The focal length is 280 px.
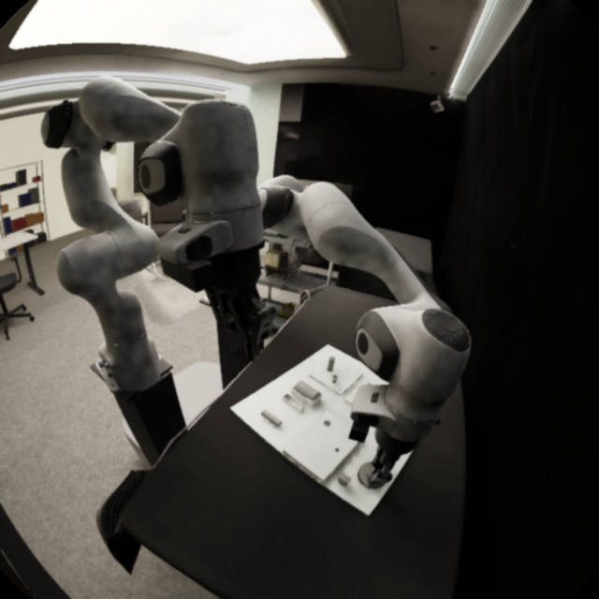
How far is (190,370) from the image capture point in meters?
1.38

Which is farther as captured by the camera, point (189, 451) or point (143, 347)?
point (143, 347)

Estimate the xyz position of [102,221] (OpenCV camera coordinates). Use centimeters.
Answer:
(-42.6, -16.9, 48.0)

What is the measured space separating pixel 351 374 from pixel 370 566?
0.49 m

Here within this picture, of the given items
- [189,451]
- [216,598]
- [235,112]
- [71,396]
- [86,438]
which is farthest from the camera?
[71,396]

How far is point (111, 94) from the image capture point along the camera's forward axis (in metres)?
0.29

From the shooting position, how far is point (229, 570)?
0.28 meters

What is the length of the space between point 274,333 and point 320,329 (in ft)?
4.56

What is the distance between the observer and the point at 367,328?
1.232ft

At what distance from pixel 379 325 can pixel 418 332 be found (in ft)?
0.23

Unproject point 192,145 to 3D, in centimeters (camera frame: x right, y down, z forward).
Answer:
(-11.2, -16.0, 24.4)

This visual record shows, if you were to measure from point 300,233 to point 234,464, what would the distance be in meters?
0.53

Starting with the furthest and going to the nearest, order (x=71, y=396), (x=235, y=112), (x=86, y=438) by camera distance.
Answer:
(x=71, y=396) > (x=86, y=438) > (x=235, y=112)

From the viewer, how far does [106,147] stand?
0.49 meters

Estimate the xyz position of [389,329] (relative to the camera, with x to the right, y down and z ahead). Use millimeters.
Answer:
(119, 40, 353)

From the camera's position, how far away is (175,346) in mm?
1986

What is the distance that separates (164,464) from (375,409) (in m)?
0.42

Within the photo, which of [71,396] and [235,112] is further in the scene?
[71,396]

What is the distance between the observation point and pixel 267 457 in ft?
1.64

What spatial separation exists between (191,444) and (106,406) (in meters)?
1.34

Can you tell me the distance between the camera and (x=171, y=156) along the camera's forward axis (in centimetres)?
25.9

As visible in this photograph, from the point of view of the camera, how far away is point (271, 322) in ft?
1.15

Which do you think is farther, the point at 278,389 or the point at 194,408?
the point at 194,408
